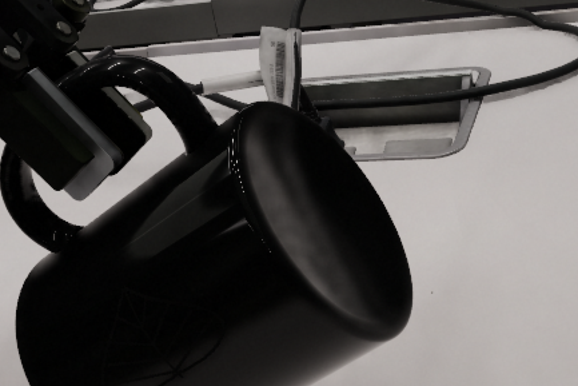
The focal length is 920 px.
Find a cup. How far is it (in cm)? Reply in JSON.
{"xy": [224, 278], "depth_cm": 24.4}
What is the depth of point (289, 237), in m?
0.252
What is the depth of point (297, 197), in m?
0.269
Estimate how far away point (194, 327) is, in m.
0.251
